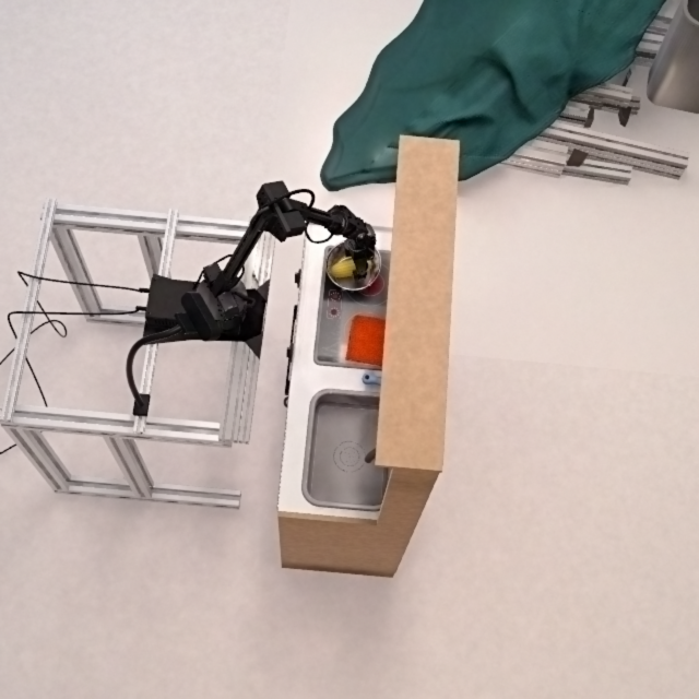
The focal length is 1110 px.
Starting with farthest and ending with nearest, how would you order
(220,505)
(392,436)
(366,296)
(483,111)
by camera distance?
1. (483,111)
2. (220,505)
3. (366,296)
4. (392,436)

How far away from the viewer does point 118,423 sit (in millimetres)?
2203

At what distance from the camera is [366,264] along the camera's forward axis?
2.291m

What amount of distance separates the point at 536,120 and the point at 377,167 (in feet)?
1.541

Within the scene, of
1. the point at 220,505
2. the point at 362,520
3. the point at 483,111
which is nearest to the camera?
the point at 362,520

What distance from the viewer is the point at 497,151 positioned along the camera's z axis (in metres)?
2.988

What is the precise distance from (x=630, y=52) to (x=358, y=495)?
1.642m

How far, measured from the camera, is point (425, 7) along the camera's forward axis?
327.6 cm

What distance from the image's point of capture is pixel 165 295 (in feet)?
7.245

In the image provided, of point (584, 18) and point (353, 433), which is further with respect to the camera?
point (584, 18)

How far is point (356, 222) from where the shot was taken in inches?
84.88

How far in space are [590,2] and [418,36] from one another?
50.8cm

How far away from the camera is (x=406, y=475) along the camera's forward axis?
1.822 metres

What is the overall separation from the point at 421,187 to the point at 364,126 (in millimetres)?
1070

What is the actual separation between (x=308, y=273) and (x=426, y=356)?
1.913 feet

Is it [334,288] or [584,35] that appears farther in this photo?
[584,35]

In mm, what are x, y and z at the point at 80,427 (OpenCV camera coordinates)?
(-530, 154, 2183)

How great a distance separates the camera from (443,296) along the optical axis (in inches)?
74.60

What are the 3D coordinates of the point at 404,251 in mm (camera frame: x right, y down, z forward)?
(96, -170, 1923)

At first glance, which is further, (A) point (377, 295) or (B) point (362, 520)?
(A) point (377, 295)

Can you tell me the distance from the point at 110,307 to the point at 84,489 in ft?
1.579

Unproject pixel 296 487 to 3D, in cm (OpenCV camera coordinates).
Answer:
(-10.5, 27.3, 219.0)

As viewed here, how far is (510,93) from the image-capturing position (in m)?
3.062
